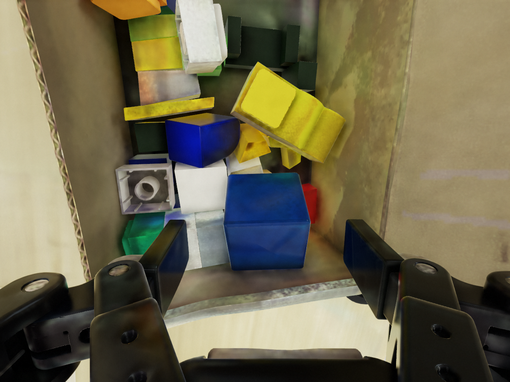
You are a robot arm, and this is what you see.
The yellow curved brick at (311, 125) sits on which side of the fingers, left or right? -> Right.
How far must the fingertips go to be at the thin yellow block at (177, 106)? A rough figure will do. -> Approx. 0.10 m.
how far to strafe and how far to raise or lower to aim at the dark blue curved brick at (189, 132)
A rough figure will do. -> 0.05 m to the left, 0.04 m up.
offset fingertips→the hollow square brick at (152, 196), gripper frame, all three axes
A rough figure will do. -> 0.07 m to the left, 0.00 m up, 0.05 m forward.
